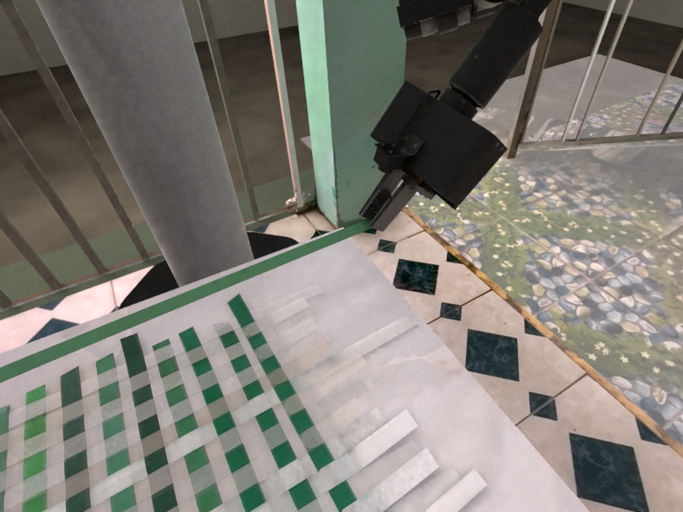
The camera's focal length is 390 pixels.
Find the distance between the green strip seen at (15, 371) and pixel (215, 436).
A: 25.2cm
B: 17.8cm
=> B: 17.8cm
How far is the green strip seen at (15, 371) from me, looking through this camera?
A: 34.7cm
B: 16.5cm
=> A: 34.7cm
How much farther into the scene does pixel (438, 6) lie than pixel (75, 370)?
A: 3.7cm
B: 6.7cm
C: 22.4cm
D: 12.3cm
=> C: 22.4cm
Roughly how far is pixel (75, 370) from pixel (476, 161) in the actual scene?
A: 45.4cm
B: 465.7cm
C: 214.3cm
D: 98.6cm
=> A: 45.4cm
distance camera pixel (172, 98)
A: 28.3cm
B: 59.5cm
C: 41.1cm
=> B: 59.5cm
